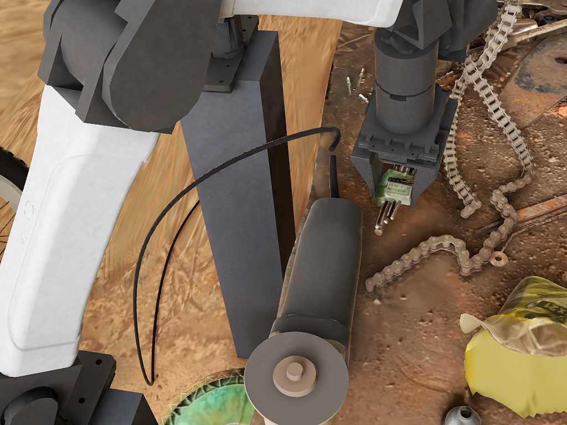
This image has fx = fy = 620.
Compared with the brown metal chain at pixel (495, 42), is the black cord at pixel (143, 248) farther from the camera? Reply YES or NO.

YES.

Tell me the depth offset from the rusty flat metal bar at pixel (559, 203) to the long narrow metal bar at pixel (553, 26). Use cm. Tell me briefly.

Just about 21.6 centimetres.

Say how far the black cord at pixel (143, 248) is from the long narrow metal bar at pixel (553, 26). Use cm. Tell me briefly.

73.5 centimetres or so.

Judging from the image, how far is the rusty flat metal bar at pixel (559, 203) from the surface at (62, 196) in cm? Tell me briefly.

~54.4 centimetres

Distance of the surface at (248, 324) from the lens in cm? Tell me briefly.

Looks like 141.2 centimetres.

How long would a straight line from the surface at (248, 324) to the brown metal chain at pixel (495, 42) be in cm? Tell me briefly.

Around 85.0 centimetres, point to point.

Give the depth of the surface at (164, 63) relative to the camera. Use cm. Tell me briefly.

34.8 centimetres.

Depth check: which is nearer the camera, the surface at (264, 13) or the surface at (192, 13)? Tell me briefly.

The surface at (192, 13) is closer to the camera.

